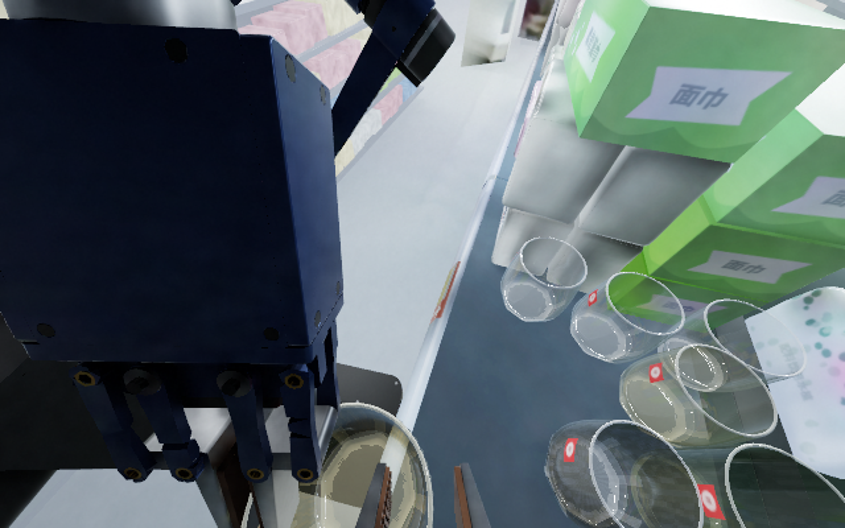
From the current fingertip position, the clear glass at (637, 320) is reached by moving 26.7 cm right, 4.6 cm up and 20.2 cm forward.
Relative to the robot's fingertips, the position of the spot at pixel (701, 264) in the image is higher.
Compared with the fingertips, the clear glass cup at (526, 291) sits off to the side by 11.8 cm right.
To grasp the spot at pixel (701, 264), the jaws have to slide right.
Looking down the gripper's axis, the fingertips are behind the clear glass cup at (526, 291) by 17.4 cm.
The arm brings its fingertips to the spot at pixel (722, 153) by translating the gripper 23.3 cm right, 19.9 cm up and 7.1 cm forward.
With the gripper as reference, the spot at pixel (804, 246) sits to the right.
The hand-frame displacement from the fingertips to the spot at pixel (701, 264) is 28.8 cm right, 11.4 cm up and 14.2 cm forward.
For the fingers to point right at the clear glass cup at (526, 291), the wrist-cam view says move up.
